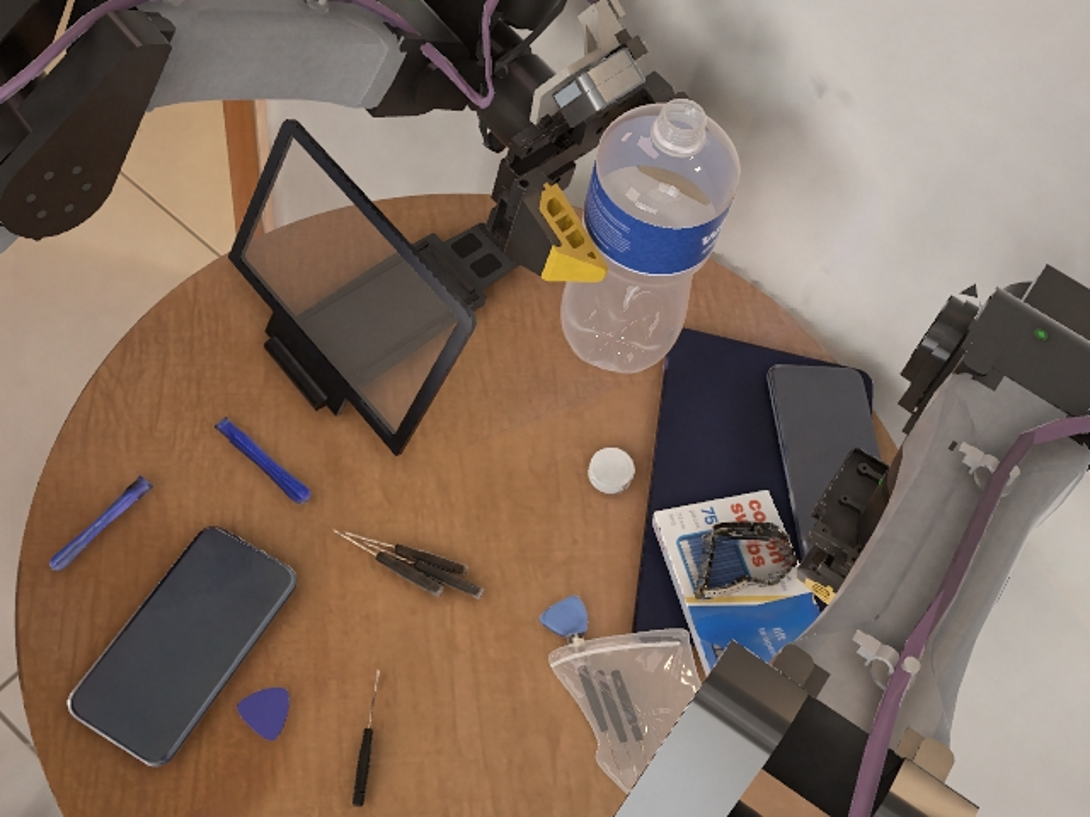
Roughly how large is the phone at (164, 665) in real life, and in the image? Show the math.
Real size ≈ 14.5 cm
Endpoints: (110, 741), (253, 544)
Apparent size = √((253 − 110)² + (741 − 544)²) = 243 px
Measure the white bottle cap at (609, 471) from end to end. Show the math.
Real size ≈ 3.2 cm
Endpoints: (595, 486), (627, 454)
Apparent size = √((627 − 595)² + (486 − 454)²) = 45 px
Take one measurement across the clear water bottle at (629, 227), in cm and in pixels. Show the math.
Real size ≈ 8.2 cm
Endpoints: (584, 210), (708, 258)
Apparent size = √((708 − 584)² + (258 − 210)²) = 133 px
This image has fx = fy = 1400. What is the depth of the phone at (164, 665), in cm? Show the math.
Distance = focal length × real size / apparent size = 1400 × 14.5 / 243 = 83.5 cm
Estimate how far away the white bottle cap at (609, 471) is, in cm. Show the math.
Distance = focal length × real size / apparent size = 1400 × 3.2 / 45 = 99.6 cm
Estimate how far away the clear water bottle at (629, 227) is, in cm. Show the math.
Distance = focal length × real size / apparent size = 1400 × 8.2 / 133 = 86.3 cm
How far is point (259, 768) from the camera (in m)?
0.822
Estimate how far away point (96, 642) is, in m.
0.847
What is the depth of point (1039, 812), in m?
1.256
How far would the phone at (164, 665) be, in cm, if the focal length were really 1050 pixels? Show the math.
Distance = focal length × real size / apparent size = 1050 × 14.5 / 243 = 62.7 cm
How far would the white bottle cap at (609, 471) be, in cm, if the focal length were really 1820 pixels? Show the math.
Distance = focal length × real size / apparent size = 1820 × 3.2 / 45 = 129.4 cm
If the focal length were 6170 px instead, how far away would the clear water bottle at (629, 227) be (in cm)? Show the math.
Distance = focal length × real size / apparent size = 6170 × 8.2 / 133 = 380.4 cm
